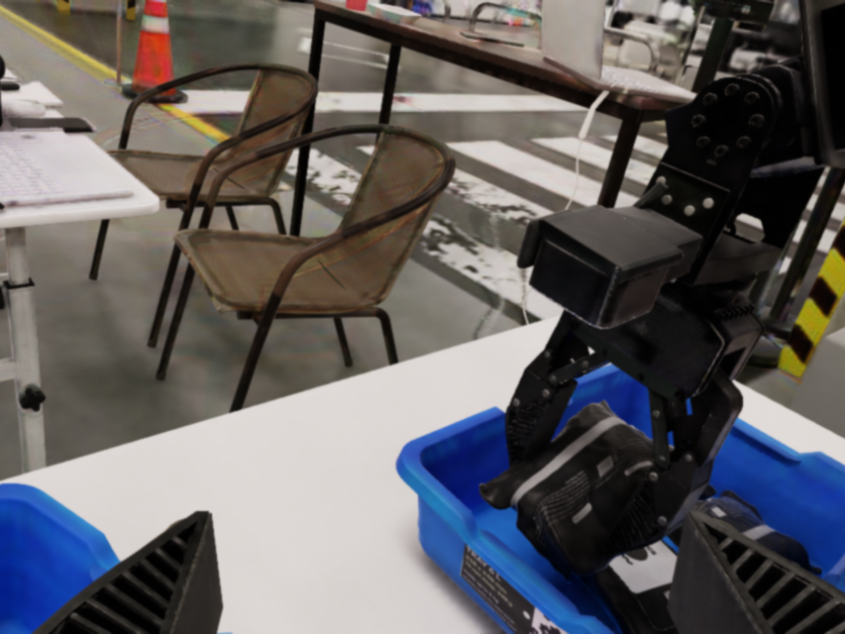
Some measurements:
Robot, how far forward along the gripper's pointing direction is the surface at (390, 452) from your fingertips, in cm?
=> around 37.3 centimeters
Tell me the along-axis distance from the gripper's tips to the surface at (813, 52). Report lengths in cm.
=> around 18.1 centimeters
What lateral correction lines the TCP up with the surface at (390, 452), in cm?
=> left by 0.4 centimeters
With depth held fixed, what translation aligns the gripper with the surface at (813, 52), in cm?
=> right by 16.6 centimeters, up by 8.6 centimeters
